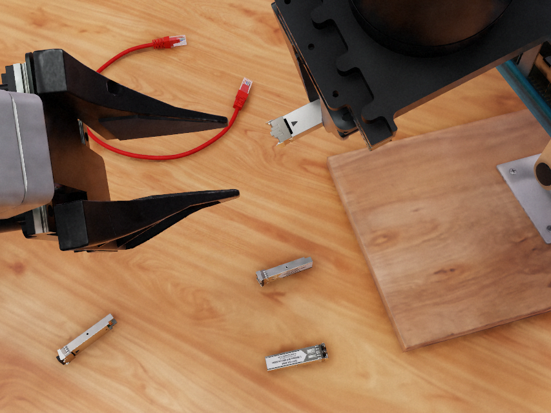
**Question:** please estimate depth for the red cable plug located at (x=246, y=83)
In cm, please.
**Answer:** 64.6

**Question:** How far does the camera sit from the silver transceiver module located at (x=304, y=126), in cm?
**Answer:** 27.9

**Question:** What's the spatial distance between the red cable plug located at (x=246, y=83) and the spot at pixel (x=54, y=54), in cm?
**Answer:** 42.2

**Question:** Tell me the distance from the camera to the spot at pixel (x=305, y=321). In cm, please.
**Answer:** 49.3

**Question:** Can you see whether the spot at pixel (x=413, y=34) or the spot at pixel (x=54, y=54) is farther from the camera?
**Answer:** spot at pixel (x=54, y=54)

**Question:** Which object lies further away from the lens, the spot at pixel (x=19, y=201) or the spot at pixel (x=236, y=12)?
**Answer:** spot at pixel (x=236, y=12)

**Question:** Measure the spot at pixel (x=236, y=12) to the silver transceiver module located at (x=304, y=126), straight line. In cm, please.
**Answer:** 52.0

**Question:** Give me the depth of the spot at pixel (x=216, y=242). In cm, please.
**Answer:** 54.1

